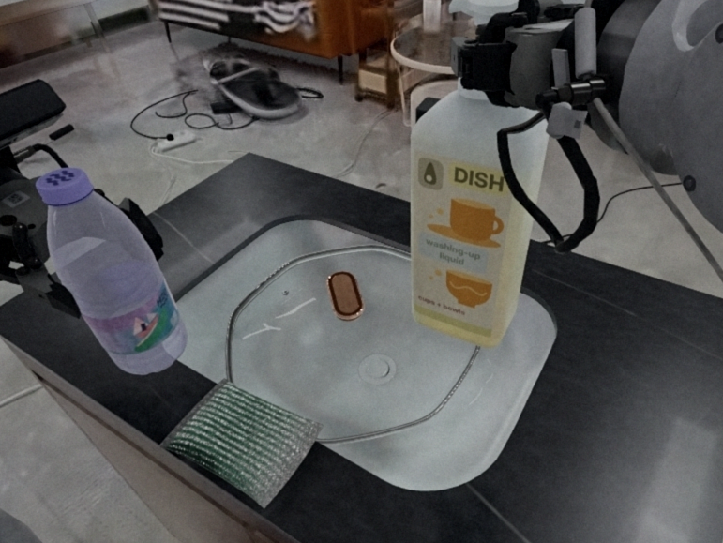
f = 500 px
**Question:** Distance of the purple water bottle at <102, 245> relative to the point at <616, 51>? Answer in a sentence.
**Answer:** It comes to 14.4 inches.

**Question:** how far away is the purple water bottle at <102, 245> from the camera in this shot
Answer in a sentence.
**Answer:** The purple water bottle at <102, 245> sits about 15.6 inches away.

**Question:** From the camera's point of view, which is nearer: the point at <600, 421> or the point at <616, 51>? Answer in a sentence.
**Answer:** I'd say the point at <616, 51>.

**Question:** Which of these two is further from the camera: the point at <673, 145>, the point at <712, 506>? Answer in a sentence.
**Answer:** The point at <712, 506>, it's more distant.

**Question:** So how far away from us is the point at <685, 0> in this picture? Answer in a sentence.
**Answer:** The camera is 6.8 inches from the point at <685, 0>.

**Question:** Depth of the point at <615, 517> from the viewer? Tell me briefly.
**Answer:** Close to 15.9 inches.

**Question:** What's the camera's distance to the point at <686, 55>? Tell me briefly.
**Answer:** About 6.3 inches from the camera.

